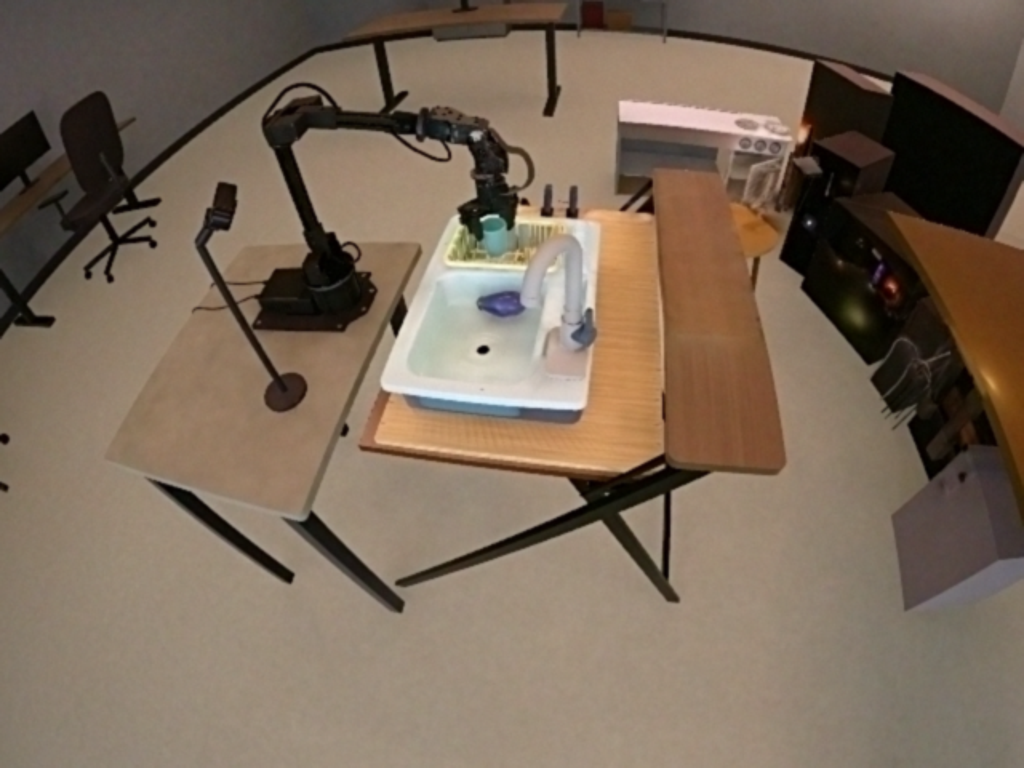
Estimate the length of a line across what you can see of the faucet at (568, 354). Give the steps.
True size ≈ 5.0 cm
Edges: (547, 351), (586, 357)
Size in pixels = sqrt((586 - 547)^2 + (357 - 351)^2) = 39 px
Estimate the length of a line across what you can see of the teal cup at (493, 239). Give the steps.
True size ≈ 6.4 cm
Edges: (493, 217), (493, 257)
Size in pixels = 257 - 217 = 40 px
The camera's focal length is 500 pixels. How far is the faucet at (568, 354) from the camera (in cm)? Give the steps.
Depth = focal length * true size / size in pixels = 500 * 5.0 / 39 = 64.1 cm
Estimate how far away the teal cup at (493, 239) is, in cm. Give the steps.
Depth = focal length * true size / size in pixels = 500 * 6.4 / 40 = 80.0 cm
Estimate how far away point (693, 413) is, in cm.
54.1
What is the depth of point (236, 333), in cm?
85.6
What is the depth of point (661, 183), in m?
0.862
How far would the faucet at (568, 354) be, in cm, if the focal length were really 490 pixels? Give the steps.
Depth = focal length * true size / size in pixels = 490 * 5.0 / 39 = 62.8 cm
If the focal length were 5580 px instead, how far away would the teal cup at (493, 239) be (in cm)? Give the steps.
Depth = focal length * true size / size in pixels = 5580 * 6.4 / 40 = 892.8 cm
